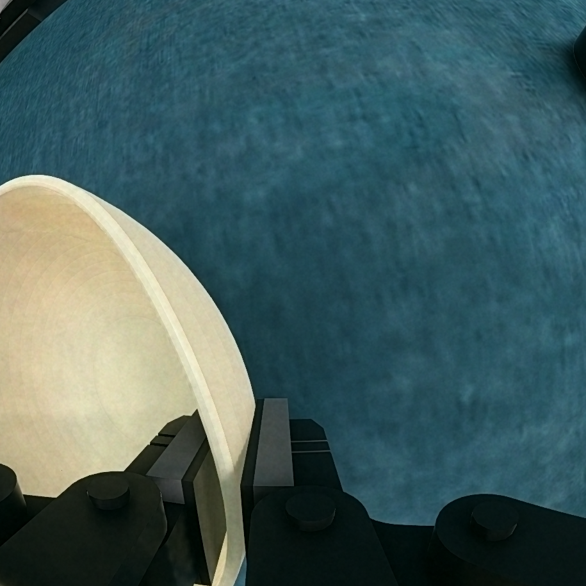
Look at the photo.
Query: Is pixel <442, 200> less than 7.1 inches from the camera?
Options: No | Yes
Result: Yes
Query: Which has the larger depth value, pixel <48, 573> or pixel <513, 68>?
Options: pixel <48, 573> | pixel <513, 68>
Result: pixel <513, 68>
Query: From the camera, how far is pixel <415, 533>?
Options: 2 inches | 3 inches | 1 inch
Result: 1 inch
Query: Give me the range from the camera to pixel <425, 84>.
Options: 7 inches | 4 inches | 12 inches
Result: 4 inches
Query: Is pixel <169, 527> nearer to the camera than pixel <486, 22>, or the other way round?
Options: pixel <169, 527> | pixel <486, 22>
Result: pixel <169, 527>
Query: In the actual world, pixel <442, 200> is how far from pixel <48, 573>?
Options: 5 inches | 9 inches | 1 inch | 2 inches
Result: 5 inches
